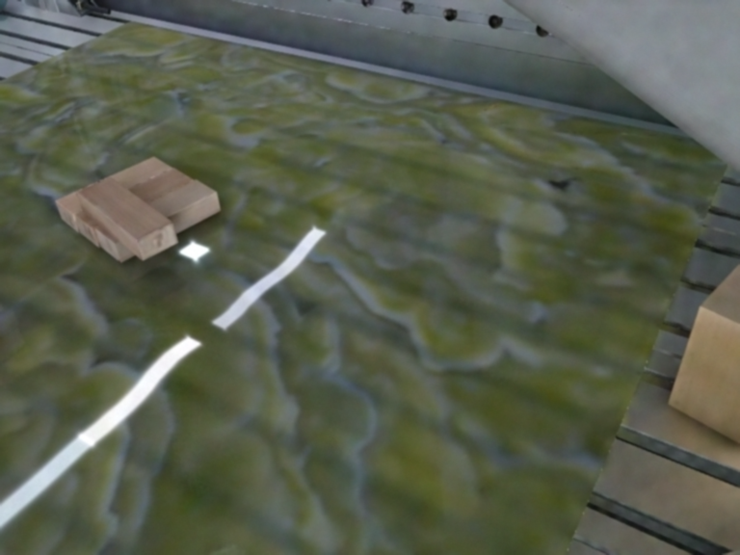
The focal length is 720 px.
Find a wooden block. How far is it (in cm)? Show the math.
Pixel: (112, 199)
Endpoints: (111, 235), (141, 199)
Apparent size = √((141 − 111)² + (235 − 199)²) = 47 px
True size ≈ 2.8 cm
Distance = focal length × true size ÷ apparent size = 720 × 2.8 ÷ 47 = 42.9 cm
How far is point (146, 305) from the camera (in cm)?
40.6
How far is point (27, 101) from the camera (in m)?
0.623
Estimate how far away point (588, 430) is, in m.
0.326
